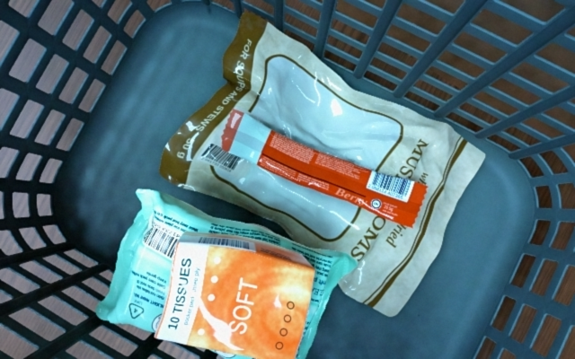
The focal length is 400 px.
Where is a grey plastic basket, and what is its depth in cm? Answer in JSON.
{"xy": [146, 106], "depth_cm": 34.0}
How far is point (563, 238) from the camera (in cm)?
35.3
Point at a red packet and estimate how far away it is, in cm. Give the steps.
Location: (320, 165)
Edges: (223, 129), (420, 208)
Span in pixels = sqrt((420 - 223)**2 + (208 - 129)**2) = 212 px
Physical span ~ 15.7 cm
Distance from the camera = focal length * physical span / span in pixels = 400 * 15.7 / 212 = 29.6 cm
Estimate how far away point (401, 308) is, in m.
0.32
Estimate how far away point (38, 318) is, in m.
0.35
